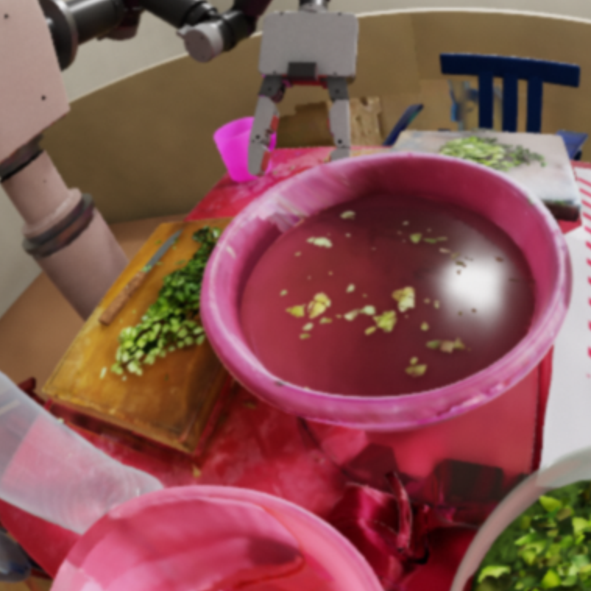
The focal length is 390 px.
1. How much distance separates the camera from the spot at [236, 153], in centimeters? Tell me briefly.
The spot at [236, 153] sits 69.0cm from the camera.
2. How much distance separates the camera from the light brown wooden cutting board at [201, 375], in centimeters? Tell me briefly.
The light brown wooden cutting board at [201, 375] sits 39.9cm from the camera.
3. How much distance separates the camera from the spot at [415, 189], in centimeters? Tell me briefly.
The spot at [415, 189] sits 47.3cm from the camera.
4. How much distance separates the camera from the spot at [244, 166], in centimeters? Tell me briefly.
The spot at [244, 166] sits 71.0cm from the camera.
